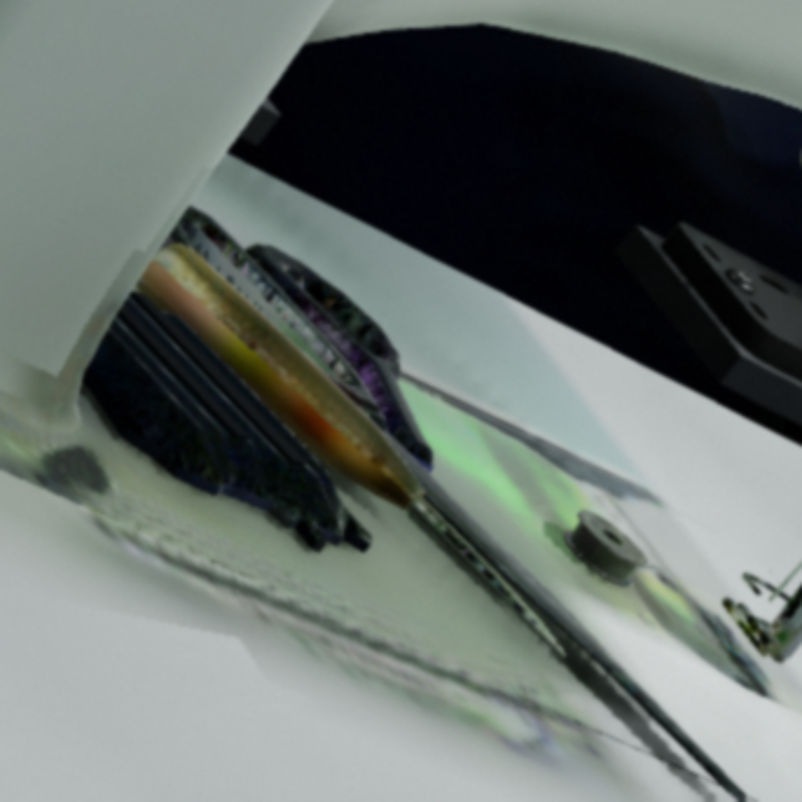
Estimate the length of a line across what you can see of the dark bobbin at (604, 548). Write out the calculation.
True size ≈ 2.0 cm
Opposite edges: (575, 526), (633, 571)
Size in the image = √((633 − 575)² + (571 − 526)²) = 73 px
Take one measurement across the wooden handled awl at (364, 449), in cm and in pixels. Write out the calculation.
True size ≈ 1.5 cm
Opposite edges: (343, 474), (381, 432)
Size in the image = √((381 − 343)² + (474 − 432)²) = 57 px
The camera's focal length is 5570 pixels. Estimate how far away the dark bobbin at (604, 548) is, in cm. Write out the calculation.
Depth = focal length × true size / size in the image = 5570 × 2.0 / 73 = 152.6 cm
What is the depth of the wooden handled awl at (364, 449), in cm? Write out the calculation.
Depth = focal length × true size / size in the image = 5570 × 1.5 / 57 = 146.6 cm
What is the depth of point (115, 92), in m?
1.288
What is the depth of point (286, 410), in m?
1.444
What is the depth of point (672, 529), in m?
1.625
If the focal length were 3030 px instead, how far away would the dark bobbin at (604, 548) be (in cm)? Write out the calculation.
Depth = focal length × true size / size in the image = 3030 × 2.0 / 73 = 83.0 cm
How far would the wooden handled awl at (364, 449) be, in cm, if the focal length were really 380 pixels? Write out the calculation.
Depth = focal length × true size / size in the image = 380 × 1.5 / 57 = 10.0 cm
